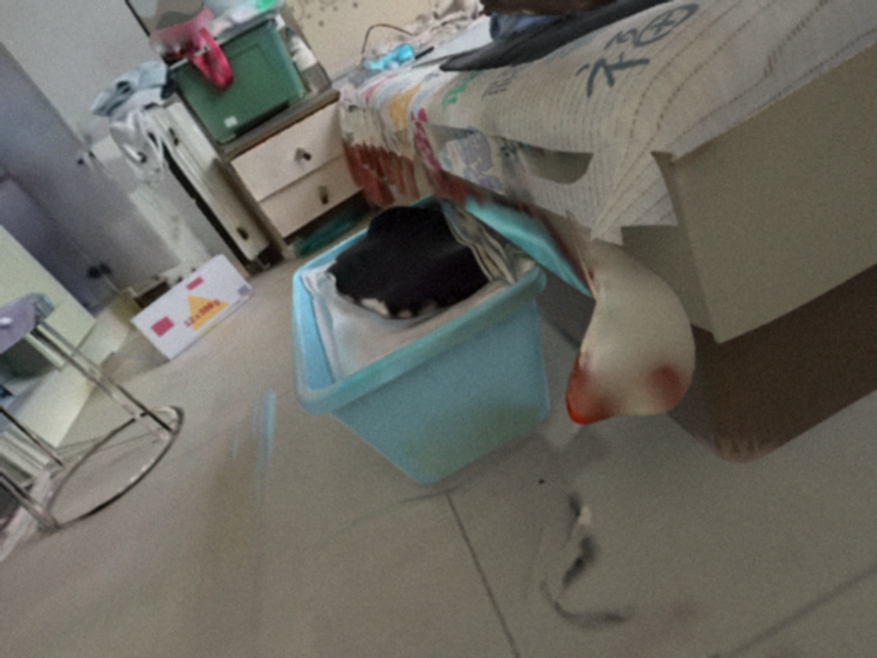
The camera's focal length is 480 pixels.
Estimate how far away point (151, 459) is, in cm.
108.4
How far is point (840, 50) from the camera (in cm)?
31.1
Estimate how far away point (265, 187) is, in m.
1.734
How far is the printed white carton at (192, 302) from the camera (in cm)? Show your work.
Actual span ≈ 36.1 cm
Edges: (149, 340), (234, 268)
Span in pixels = sqrt((234 - 149)^2 + (340 - 268)^2) = 111 px
Depth = focal length * actual span / span in pixels = 480 * 36.1 / 111 = 156.1 cm
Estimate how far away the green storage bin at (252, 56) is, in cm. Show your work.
Actual span ≈ 41.5 cm
Edges: (190, 111), (290, 60)
Span in pixels = sqrt((290 - 190)^2 + (111 - 60)^2) = 112 px
Depth = focal length * actual span / span in pixels = 480 * 41.5 / 112 = 177.9 cm
